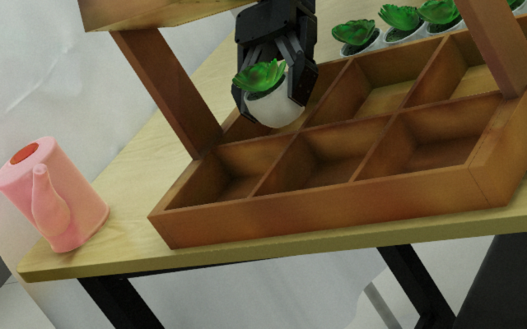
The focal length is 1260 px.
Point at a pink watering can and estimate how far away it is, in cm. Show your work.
Location: (70, 215)
Edges: (17, 152), (88, 240)
Apparent size = sqrt((88 - 17)^2 + (240 - 152)^2) = 113 px
Actual size ≈ 14.2 cm
Distance = focal length * actual size / apparent size = 1260 * 14.2 / 113 = 158.3 cm
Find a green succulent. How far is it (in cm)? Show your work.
Location: (278, 111)
Edges: (255, 63), (281, 126)
Apparent size = sqrt((281 - 255)^2 + (126 - 63)^2) = 68 px
Actual size ≈ 7.8 cm
Distance = focal length * actual size / apparent size = 1260 * 7.8 / 68 = 144.5 cm
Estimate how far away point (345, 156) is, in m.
1.320
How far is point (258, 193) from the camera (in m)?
1.271
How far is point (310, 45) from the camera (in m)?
1.402
